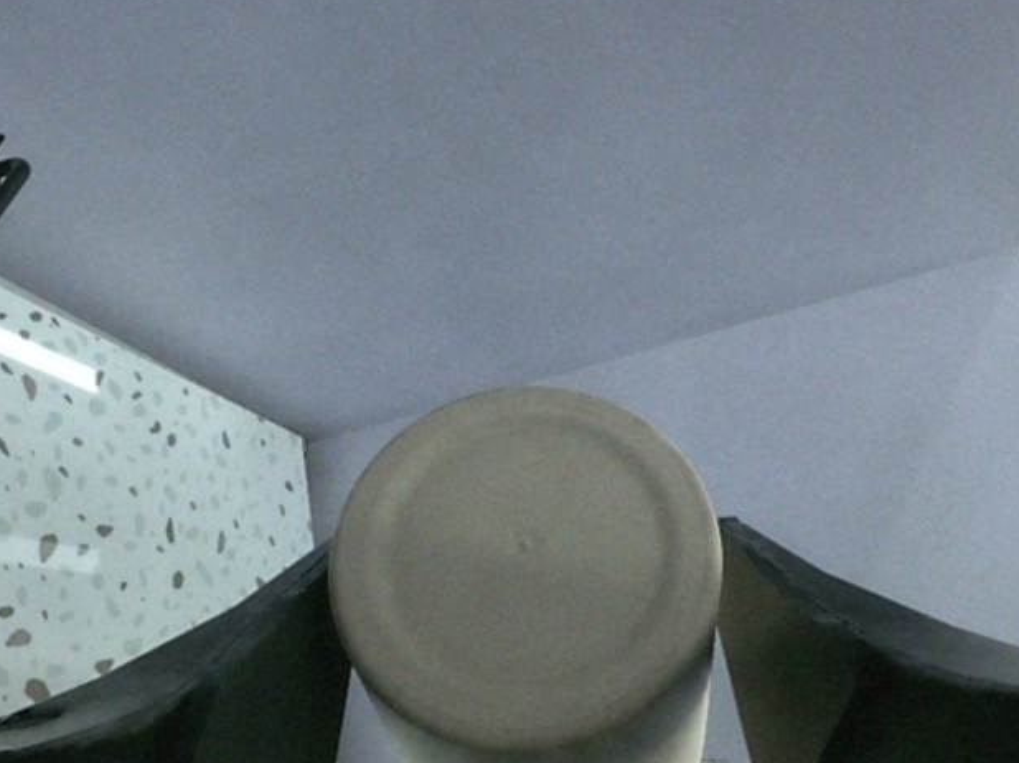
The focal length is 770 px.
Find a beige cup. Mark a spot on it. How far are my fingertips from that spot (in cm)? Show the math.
Where the fingertips would meet: pixel (530, 521), depth ~ 14.4 cm
Beige cup: pixel (492, 612), depth ~ 11.4 cm
Forward = object depth - fingertip depth = 11.4 - 14.4 = -3.0 cm
Right of the fingertips ~ -0.4 cm
Down from the fingertips ~ 1.1 cm
Total distance = sqrt(forward**2 + right**2 + down**2) = sqrt((-3.0)**2 + (-0.4)**2 + 1.1**2) = 3.2 cm
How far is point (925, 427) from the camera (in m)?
0.91
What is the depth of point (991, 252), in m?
0.94
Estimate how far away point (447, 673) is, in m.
0.11
